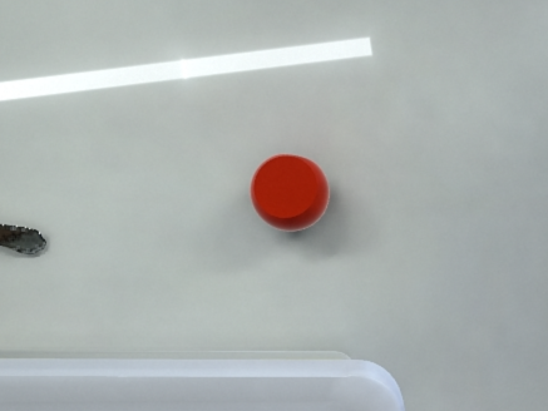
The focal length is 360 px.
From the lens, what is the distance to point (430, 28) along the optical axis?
28.1cm

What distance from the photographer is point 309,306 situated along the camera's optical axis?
0.270 metres

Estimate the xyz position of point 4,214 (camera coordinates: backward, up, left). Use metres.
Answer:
(-0.333, -0.009, 0.198)

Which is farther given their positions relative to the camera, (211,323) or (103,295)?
(103,295)

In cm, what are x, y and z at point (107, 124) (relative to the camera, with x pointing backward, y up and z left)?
(-32.7, 6.3, 12.4)

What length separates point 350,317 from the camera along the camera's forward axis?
0.261 meters

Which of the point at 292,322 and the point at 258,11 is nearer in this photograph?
the point at 292,322

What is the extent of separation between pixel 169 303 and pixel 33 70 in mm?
220

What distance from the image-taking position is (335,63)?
0.294 meters

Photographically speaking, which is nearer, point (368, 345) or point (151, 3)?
point (368, 345)

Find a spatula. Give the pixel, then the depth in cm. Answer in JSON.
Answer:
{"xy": [31, 244], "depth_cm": 31.8}

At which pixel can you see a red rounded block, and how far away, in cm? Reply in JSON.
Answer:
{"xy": [300, 189], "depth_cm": 24.1}

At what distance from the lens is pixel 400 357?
0.249 m

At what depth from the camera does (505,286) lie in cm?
23.8

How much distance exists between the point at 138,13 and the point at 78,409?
0.298 metres

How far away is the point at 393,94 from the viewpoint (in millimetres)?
280

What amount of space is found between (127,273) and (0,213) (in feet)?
0.362

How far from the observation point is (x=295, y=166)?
0.244 meters

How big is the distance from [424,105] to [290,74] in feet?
0.367
